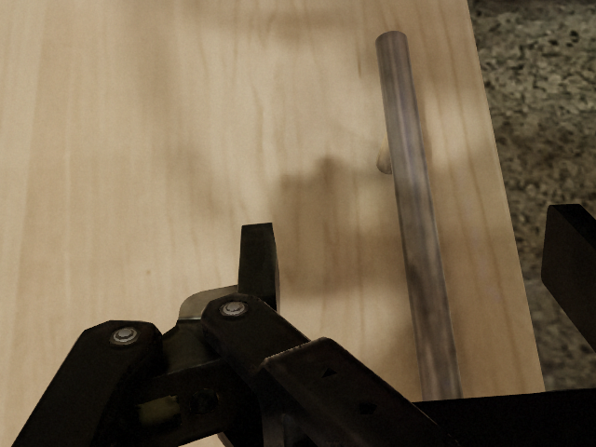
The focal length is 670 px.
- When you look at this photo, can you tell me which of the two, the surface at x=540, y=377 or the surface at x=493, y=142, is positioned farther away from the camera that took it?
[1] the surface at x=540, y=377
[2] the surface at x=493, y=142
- 2
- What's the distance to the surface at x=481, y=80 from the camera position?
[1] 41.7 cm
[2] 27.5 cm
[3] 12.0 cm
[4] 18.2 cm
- 2
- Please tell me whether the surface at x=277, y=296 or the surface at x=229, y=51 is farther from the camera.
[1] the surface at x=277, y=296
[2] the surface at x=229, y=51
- 2
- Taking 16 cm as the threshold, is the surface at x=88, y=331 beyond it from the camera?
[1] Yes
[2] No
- 2
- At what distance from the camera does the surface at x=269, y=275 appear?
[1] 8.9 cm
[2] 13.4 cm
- 2
